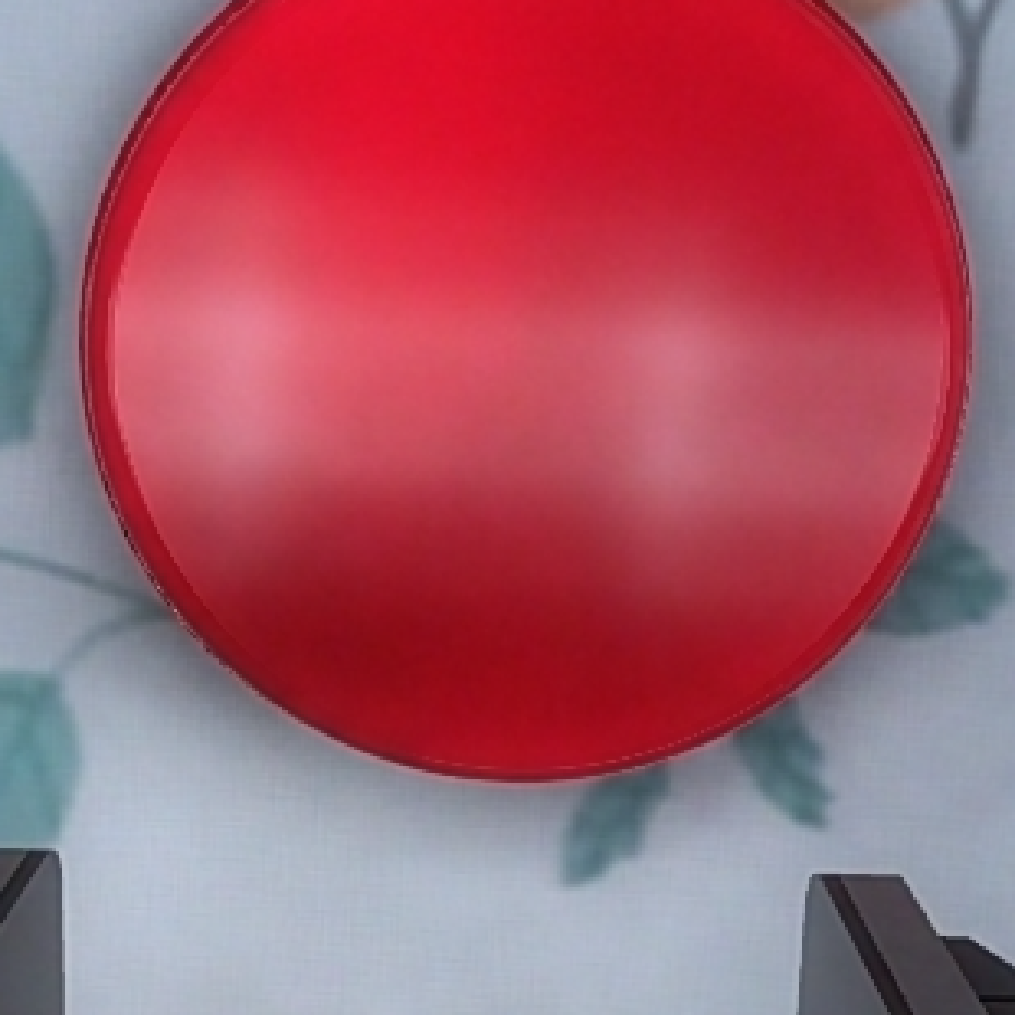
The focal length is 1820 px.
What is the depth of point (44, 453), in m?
0.208
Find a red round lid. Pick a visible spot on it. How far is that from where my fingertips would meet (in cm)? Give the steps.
Where the fingertips would meet: at (431, 980), depth ≈ 14.8 cm
Red round lid: at (371, 293), depth ≈ 18.9 cm
Forward = object depth − fingertip depth = 18.9 − 14.8 = 4.1 cm
Right of the fingertips ≈ -0.7 cm
Down from the fingertips ≈ -6.1 cm
Total distance = √(forward² + right² + down²) = √(4.1² + (-0.7)² + (-6.1)²) = 7.4 cm
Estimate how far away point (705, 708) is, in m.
0.199
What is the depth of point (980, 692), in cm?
21.3
